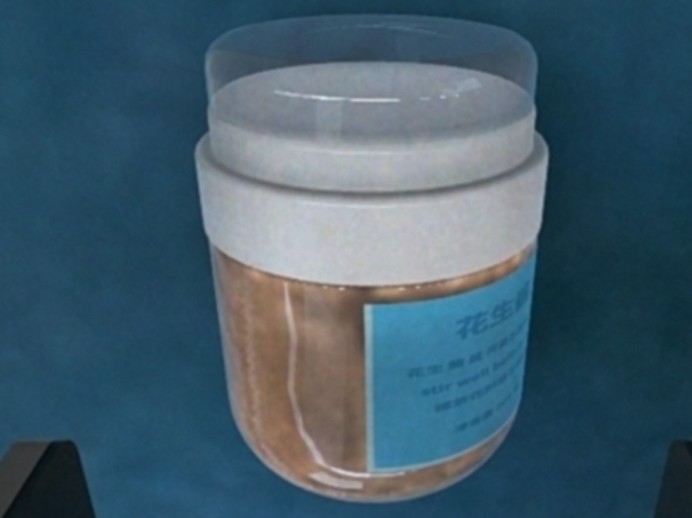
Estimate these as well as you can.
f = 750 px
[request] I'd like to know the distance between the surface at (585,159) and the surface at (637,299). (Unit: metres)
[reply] 0.046 metres
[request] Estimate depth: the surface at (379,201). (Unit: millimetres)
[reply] 126 millimetres
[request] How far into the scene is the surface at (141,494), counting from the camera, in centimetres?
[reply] 25.1 centimetres
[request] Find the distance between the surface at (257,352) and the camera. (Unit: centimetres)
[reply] 15.0 centimetres
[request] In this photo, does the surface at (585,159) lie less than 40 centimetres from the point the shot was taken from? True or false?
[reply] true
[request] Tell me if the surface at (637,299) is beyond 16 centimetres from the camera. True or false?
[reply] true
